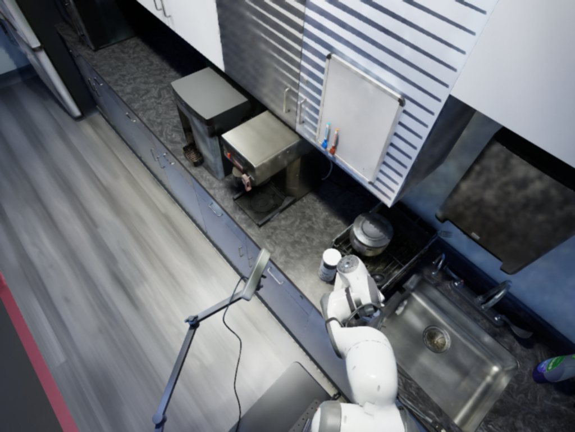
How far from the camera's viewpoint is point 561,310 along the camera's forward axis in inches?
49.44

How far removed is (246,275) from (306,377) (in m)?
0.94

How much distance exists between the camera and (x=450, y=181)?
1.32 metres

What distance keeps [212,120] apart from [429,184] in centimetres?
96.4

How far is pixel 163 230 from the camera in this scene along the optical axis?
2.58m

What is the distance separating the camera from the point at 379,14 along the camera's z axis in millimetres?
798

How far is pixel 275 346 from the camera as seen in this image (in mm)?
2154

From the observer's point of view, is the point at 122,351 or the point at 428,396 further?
the point at 122,351

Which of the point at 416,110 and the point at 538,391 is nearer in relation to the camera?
the point at 416,110

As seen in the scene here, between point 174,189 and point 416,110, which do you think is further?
point 174,189

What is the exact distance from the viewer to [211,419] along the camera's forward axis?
75.81 inches

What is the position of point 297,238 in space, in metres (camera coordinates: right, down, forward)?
(0.050, 0.109, 1.609)

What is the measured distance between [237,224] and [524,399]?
136.9 centimetres

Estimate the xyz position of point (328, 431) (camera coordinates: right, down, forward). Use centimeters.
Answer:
(7.7, 40.5, 63.4)

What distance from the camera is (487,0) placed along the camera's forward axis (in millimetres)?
620

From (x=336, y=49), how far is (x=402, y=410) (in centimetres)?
92.1

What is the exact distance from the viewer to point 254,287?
3.476 feet
